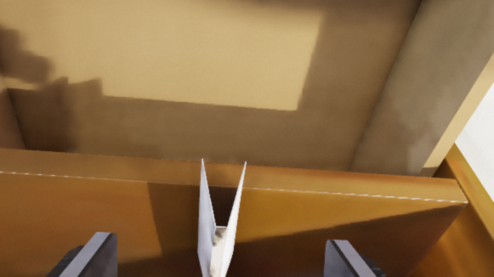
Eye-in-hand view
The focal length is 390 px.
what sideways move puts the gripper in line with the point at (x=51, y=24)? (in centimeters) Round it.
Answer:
13 centimeters left
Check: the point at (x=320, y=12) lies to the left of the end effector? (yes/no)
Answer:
no
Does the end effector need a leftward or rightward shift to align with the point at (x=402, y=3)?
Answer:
right
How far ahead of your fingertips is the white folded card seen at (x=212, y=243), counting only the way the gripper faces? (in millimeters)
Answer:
43 millimeters
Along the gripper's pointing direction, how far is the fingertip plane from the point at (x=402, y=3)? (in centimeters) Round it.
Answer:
14 centimeters
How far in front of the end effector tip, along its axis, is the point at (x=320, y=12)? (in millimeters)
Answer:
148 millimeters
